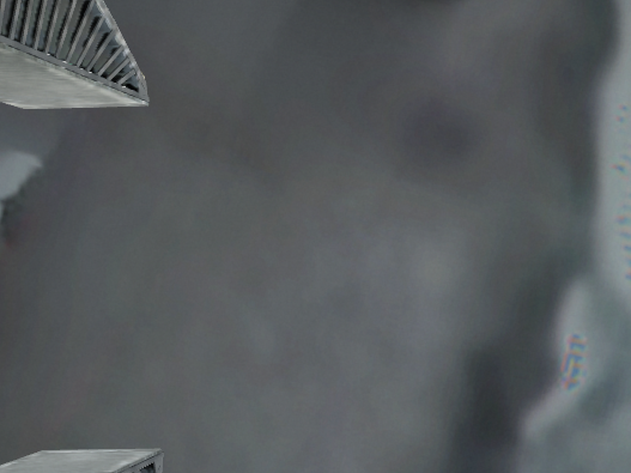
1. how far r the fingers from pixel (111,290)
It's 14.2 centimetres.
